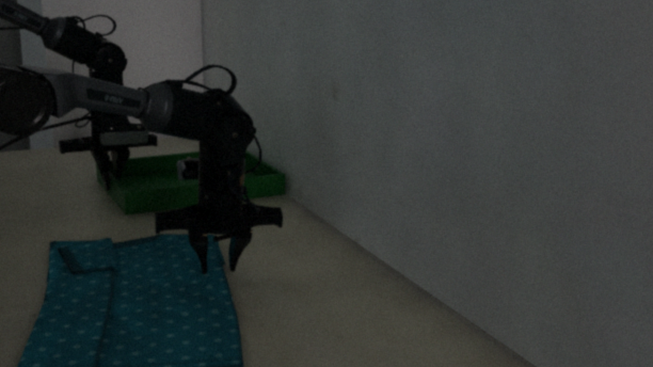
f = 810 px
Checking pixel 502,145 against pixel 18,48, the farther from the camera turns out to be pixel 18,48.
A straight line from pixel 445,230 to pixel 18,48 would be 2036 mm long.
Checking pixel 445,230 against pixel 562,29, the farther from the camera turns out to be pixel 445,230.
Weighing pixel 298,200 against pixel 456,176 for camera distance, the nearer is pixel 456,176.
